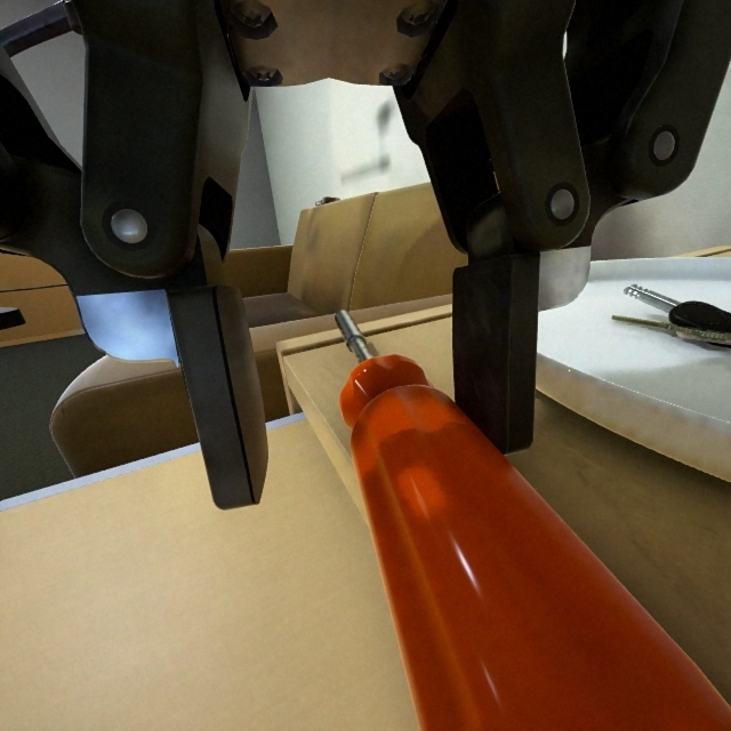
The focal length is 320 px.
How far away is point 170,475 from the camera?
0.149 m

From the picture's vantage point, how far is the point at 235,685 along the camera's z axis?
79 mm

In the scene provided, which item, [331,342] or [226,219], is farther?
[331,342]

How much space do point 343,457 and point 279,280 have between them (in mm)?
1831

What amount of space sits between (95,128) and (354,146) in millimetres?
1804

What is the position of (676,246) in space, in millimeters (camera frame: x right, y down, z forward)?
(556, -213, 566)

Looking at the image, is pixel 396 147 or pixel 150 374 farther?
pixel 396 147

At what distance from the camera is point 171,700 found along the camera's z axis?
0.254ft

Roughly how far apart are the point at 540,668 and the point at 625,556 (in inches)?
2.13

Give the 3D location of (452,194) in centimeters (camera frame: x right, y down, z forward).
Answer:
(1.8, -3.6, 6.7)

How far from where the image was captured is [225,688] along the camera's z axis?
7.9cm

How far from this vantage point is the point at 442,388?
0.431ft

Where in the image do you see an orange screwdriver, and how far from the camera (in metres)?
[547, 647], 0.029 metres

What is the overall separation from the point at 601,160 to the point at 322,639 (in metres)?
0.125

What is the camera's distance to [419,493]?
0.159ft

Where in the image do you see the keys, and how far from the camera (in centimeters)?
(693, 327), 14.0 centimeters

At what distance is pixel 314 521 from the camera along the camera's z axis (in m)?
0.121

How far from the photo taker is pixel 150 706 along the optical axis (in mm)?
77

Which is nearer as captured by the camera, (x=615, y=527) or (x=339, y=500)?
(x=615, y=527)
